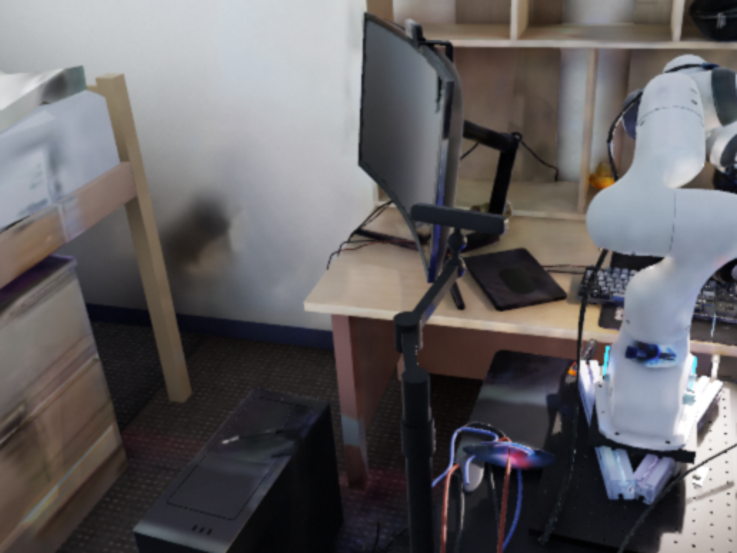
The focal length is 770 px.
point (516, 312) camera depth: 5.6ft
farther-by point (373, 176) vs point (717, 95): 2.6ft
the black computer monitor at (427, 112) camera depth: 5.4ft
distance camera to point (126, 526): 7.3ft
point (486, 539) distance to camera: 3.9ft
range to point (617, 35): 6.4ft
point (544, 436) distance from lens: 4.6ft
